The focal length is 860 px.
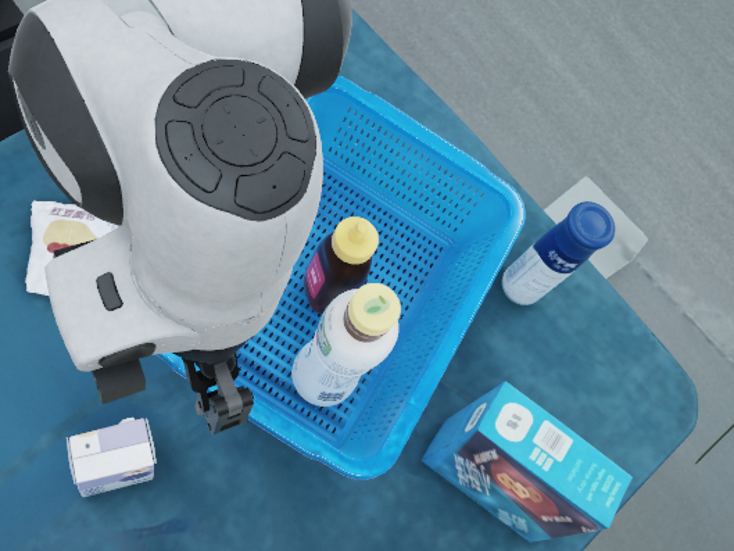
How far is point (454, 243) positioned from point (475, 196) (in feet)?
0.253

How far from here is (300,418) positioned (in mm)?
862

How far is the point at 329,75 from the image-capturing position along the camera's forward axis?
468 mm

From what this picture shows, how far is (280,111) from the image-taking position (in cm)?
36.6

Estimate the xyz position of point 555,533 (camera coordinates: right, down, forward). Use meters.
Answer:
(0.177, 0.242, 0.814)

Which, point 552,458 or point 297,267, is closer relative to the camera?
point 552,458

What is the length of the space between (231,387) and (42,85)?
239 millimetres

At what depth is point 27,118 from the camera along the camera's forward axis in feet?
1.416

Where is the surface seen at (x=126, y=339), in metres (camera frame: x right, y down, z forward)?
(-0.128, 0.034, 0.462)

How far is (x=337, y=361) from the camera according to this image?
0.727m

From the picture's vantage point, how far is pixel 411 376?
2.707 ft

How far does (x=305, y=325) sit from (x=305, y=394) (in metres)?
0.080

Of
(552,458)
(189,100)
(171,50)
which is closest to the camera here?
(189,100)

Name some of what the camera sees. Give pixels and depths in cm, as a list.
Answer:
- blue box (511, 462): 74.5 cm
- white drink bottle (314, 367): 79.6 cm
- blue basket (459, 269): 91.2 cm
- spray can (557, 265): 86.4 cm
- small box (117, 448): 73.1 cm

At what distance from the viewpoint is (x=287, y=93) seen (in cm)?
37.0

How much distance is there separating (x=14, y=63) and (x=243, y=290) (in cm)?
15.1

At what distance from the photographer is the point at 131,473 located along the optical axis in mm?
743

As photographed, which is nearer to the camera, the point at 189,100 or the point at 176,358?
the point at 189,100
